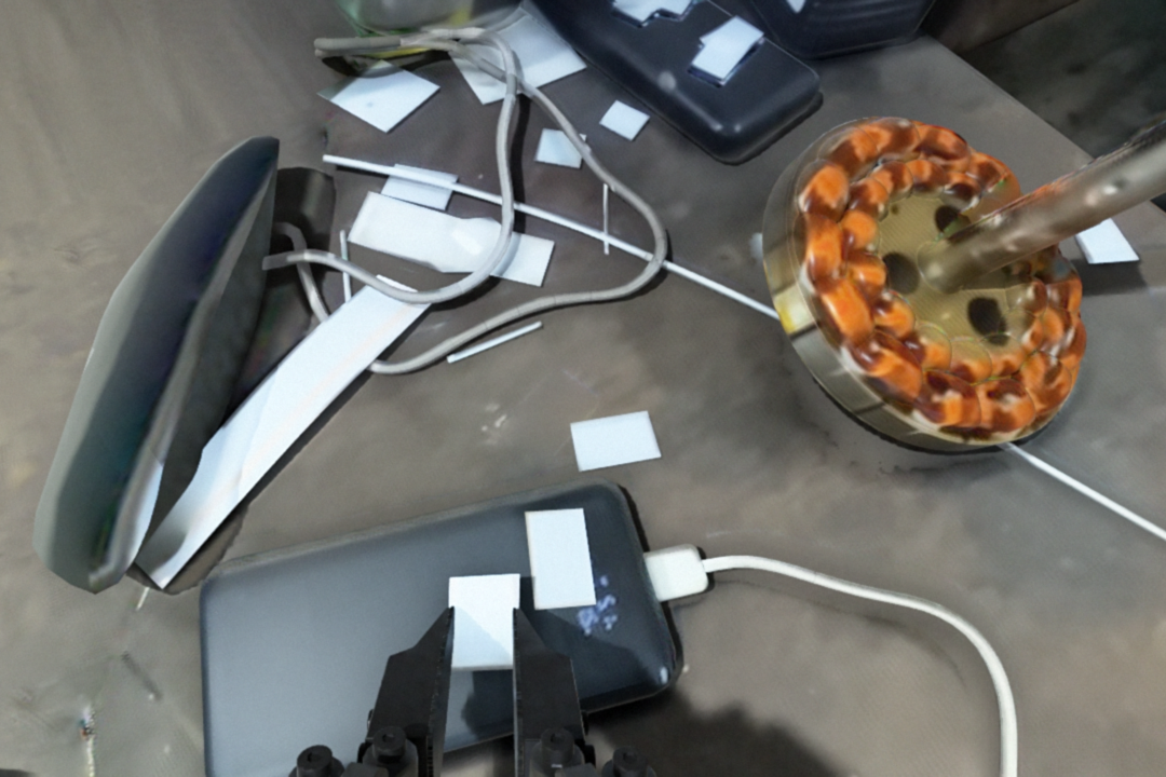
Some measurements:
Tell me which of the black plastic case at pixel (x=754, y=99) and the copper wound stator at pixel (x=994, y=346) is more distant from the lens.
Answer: black plastic case
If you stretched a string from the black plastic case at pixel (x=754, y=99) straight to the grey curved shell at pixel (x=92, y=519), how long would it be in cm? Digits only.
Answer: 30.3
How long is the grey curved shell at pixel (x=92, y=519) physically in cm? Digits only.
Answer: 16.3
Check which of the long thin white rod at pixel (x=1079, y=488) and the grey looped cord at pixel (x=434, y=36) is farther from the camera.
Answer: grey looped cord
